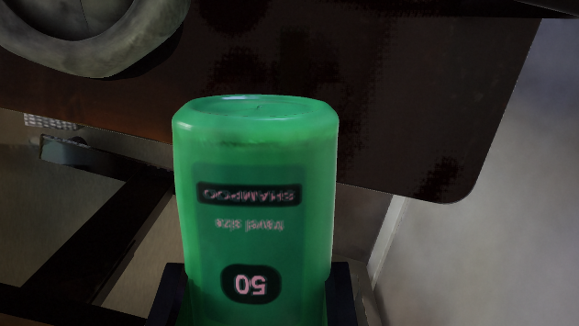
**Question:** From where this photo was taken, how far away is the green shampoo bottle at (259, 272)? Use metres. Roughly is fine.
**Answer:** About 0.10m from the camera.

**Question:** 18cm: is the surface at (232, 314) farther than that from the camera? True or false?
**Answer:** False

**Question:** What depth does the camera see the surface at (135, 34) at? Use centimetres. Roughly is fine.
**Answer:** Close to 14cm.

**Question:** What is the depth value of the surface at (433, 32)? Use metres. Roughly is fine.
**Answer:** Looks like 0.32m.

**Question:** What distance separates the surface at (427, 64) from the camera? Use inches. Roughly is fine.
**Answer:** The depth is 13in.

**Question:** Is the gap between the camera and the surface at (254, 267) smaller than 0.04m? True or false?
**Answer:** False

